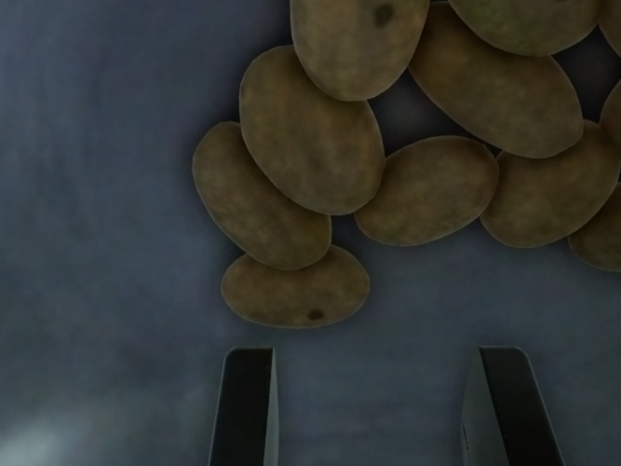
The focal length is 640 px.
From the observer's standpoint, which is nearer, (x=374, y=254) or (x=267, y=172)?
(x=267, y=172)

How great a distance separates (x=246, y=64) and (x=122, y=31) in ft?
0.047

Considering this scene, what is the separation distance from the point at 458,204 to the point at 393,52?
0.021 meters

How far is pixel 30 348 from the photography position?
0.300 feet

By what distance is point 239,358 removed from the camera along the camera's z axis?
0.085 meters

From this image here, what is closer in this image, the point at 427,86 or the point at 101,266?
the point at 427,86

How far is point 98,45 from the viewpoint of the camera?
0.071 m

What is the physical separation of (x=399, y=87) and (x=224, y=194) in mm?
25

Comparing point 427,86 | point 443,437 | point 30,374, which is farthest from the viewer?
point 443,437

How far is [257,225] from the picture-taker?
0.257ft

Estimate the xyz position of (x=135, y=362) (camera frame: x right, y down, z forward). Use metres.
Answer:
(-0.028, 0.021, 0.103)

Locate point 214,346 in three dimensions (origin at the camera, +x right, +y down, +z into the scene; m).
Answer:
(-0.016, 0.019, 0.107)

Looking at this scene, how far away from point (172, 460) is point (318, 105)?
0.069 m

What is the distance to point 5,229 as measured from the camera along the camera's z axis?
82 millimetres

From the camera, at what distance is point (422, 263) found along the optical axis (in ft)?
0.317

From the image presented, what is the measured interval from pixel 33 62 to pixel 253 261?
0.037 meters

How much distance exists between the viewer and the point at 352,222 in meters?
0.093

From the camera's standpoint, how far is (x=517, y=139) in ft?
0.222

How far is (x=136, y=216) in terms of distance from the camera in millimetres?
90

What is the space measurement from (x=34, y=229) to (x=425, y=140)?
0.171 ft

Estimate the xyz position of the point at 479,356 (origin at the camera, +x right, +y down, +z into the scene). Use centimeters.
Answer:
(2.3, 1.7, 8.6)

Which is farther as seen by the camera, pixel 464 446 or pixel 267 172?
pixel 464 446

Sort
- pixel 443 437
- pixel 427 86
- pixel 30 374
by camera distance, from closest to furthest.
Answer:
pixel 427 86
pixel 30 374
pixel 443 437
